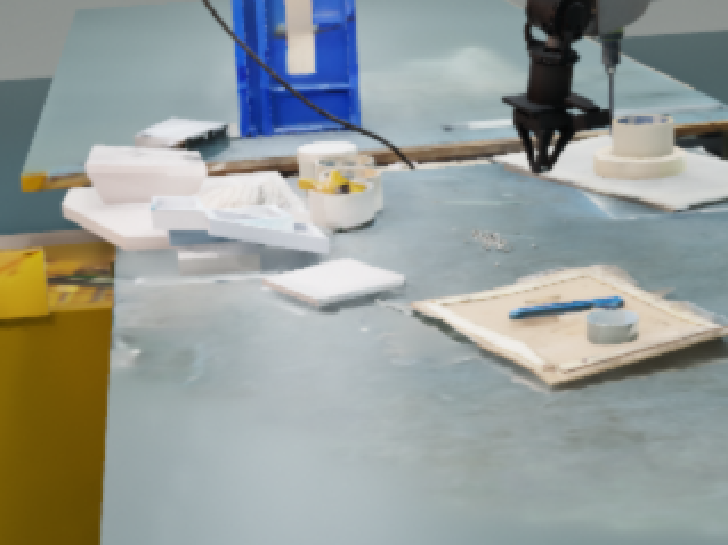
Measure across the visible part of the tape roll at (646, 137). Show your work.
Real size ≈ 8.4 cm
Edge pixels: (612, 136), (672, 136)
Size in the image = 672 - 612 = 60 px
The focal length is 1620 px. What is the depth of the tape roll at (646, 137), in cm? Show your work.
Depth = focal length * real size / size in the image = 1620 * 8.4 / 60 = 226.8 cm
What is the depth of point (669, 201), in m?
2.158
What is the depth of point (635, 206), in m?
2.210
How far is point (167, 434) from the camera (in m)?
1.486
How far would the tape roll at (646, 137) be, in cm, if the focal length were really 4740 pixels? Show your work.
Depth = focal length * real size / size in the image = 4740 * 8.4 / 60 = 663.6 cm
